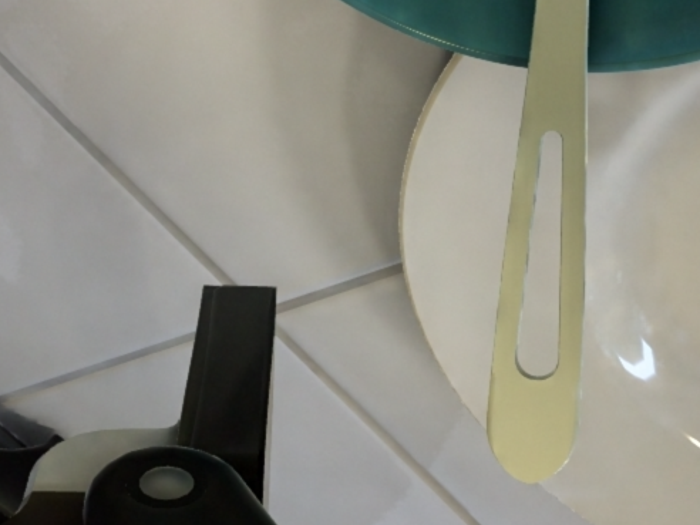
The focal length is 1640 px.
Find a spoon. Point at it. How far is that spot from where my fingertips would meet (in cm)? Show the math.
Where the fingertips would meet: pixel (540, 366), depth: about 17.0 cm
Spoon: pixel (529, 450), depth: about 22.6 cm
Forward = object depth - fingertip depth = 22.6 - 17.0 = 5.6 cm
Right of the fingertips: about 0.8 cm
Down from the fingertips: about 1.3 cm
Total distance = sqrt(forward^2 + right^2 + down^2) = sqrt(5.6^2 + 0.8^2 + 1.3^2) = 5.8 cm
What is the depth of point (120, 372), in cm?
42.5
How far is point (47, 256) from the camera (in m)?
0.396
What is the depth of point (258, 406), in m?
0.138
